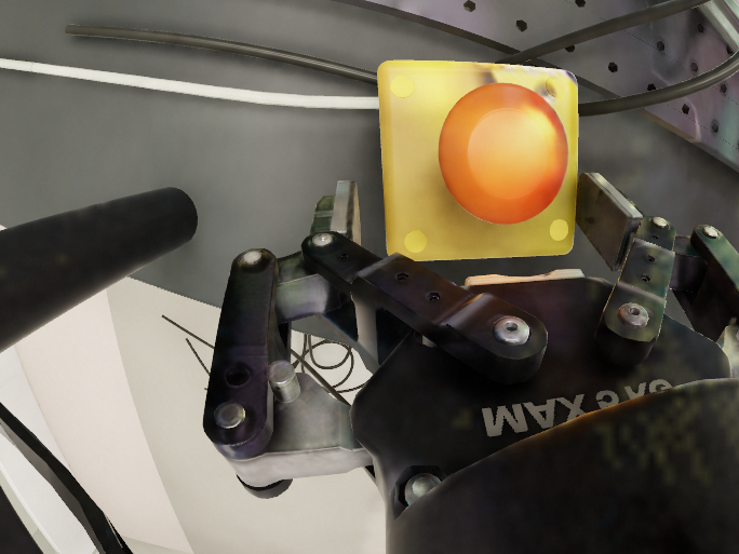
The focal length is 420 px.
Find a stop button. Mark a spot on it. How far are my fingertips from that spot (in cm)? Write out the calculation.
Where the fingertips would meet: pixel (466, 181), depth ≈ 16.5 cm
Stop button: pixel (458, 121), depth ≈ 10.5 cm
Forward = object depth - fingertip depth = 10.5 - 16.5 = -6.0 cm
Right of the fingertips ≈ -1.4 cm
Down from the fingertips ≈ -0.7 cm
Straight-line distance = sqrt(forward^2 + right^2 + down^2) = sqrt((-6.0)^2 + (-1.4)^2 + (-0.7)^2) = 6.2 cm
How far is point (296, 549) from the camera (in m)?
1.223
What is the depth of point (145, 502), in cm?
118.9
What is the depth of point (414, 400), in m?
0.070
